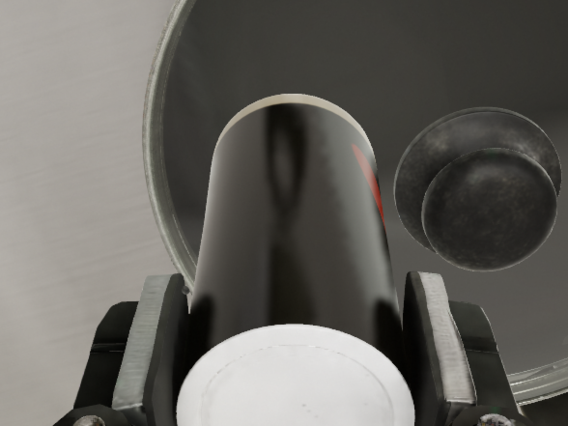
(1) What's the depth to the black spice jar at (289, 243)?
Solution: 6.1 inches
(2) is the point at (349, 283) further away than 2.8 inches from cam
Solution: yes
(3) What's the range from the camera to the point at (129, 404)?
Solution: 5.1 inches
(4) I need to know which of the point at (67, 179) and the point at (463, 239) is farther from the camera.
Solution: the point at (67, 179)
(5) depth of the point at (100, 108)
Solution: 17.2 inches
